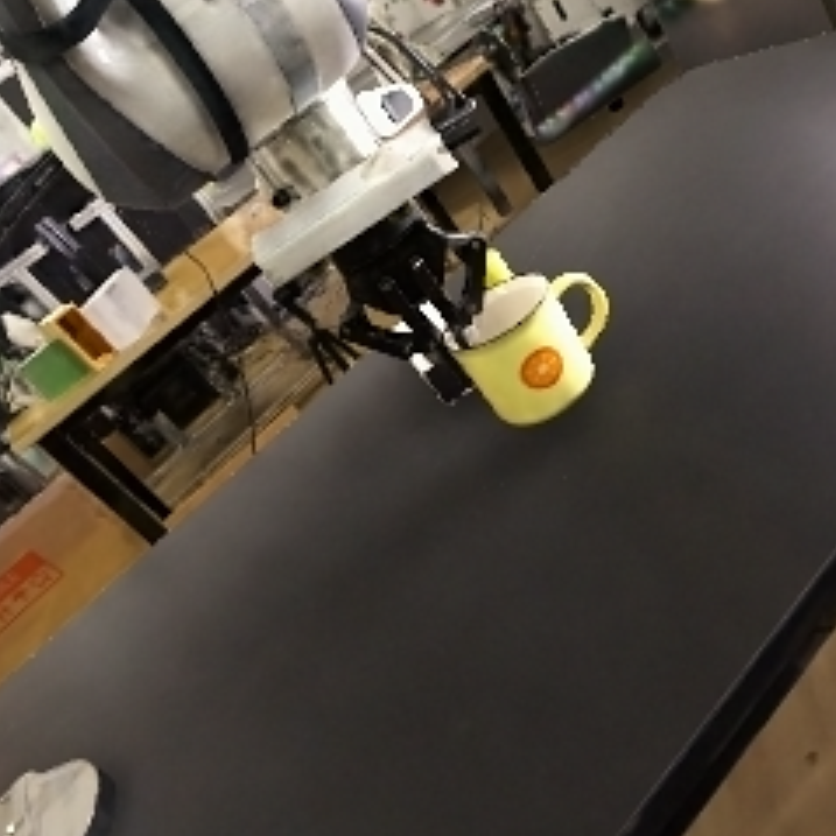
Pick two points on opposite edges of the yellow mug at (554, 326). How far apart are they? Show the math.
True span ≈ 12.3 cm
Edges: (479, 384), (601, 292)
Apparent span = √((601 - 479)² + (384 - 292)²) = 153 px
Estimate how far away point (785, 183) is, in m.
0.733
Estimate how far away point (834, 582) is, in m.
0.405
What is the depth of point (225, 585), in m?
0.739
